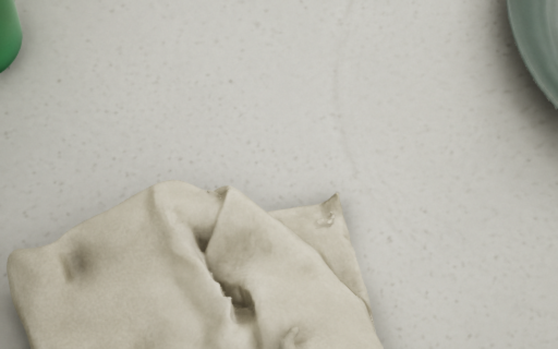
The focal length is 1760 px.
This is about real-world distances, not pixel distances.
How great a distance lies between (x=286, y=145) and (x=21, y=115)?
16.0 cm

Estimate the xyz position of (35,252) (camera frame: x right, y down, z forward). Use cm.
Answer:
(-12.7, 4.1, 91.9)

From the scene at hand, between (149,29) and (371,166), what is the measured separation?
0.531 feet

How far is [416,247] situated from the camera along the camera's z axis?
3.031ft

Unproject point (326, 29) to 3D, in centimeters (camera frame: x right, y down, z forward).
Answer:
(2.7, -8.1, 99.1)

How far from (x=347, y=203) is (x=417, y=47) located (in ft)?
0.327

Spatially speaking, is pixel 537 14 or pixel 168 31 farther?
pixel 168 31

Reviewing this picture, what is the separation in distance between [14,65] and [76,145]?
2.73 inches

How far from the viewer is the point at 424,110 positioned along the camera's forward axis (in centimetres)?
95.7

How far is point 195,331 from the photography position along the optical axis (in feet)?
2.945

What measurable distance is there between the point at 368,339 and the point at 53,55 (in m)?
0.272

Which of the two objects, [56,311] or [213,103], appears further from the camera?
[213,103]

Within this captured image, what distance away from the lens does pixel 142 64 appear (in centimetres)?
100.8

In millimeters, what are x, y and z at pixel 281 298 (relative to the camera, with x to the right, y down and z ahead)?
(1, 62, 886)

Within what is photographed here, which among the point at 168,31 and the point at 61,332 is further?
the point at 168,31

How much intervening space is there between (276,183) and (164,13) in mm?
133

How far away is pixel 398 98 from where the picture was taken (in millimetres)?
963

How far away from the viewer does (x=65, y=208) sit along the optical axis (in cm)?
97.9

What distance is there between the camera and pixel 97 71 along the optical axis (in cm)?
101.3

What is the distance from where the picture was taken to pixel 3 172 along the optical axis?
997mm

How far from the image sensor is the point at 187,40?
100.8 centimetres
